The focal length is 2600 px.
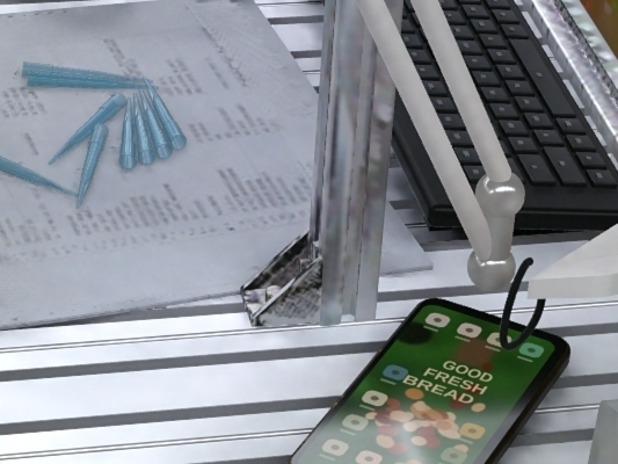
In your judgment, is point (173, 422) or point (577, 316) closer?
point (173, 422)

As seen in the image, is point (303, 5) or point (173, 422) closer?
point (173, 422)

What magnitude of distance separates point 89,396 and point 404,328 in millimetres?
153

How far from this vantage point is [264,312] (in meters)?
1.229

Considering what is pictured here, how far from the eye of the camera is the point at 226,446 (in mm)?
1157

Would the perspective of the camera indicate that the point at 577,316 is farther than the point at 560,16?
No

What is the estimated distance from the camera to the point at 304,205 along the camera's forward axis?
4.341ft

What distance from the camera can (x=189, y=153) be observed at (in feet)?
4.459

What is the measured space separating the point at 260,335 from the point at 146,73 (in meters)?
0.248

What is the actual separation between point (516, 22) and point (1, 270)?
1.186 feet

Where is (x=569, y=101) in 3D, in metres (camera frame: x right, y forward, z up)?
(0.140, 1.395, 0.070)

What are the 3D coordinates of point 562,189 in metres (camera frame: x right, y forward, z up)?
(0.128, 1.312, 0.021)

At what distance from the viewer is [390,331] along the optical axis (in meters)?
1.240

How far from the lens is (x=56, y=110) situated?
1388 millimetres

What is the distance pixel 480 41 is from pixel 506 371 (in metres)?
0.290

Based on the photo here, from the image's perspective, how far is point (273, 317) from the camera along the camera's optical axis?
1.232m

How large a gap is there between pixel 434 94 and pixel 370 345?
0.191m

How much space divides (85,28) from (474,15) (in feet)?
0.720

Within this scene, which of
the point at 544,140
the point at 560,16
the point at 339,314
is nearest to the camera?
the point at 339,314

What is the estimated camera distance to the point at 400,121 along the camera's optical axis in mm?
1344

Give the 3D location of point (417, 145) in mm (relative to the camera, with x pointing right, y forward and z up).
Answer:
(56, 1325, 44)

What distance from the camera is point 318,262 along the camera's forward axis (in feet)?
4.004

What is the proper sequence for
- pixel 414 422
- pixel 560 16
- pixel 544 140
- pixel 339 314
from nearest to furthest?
1. pixel 414 422
2. pixel 339 314
3. pixel 544 140
4. pixel 560 16
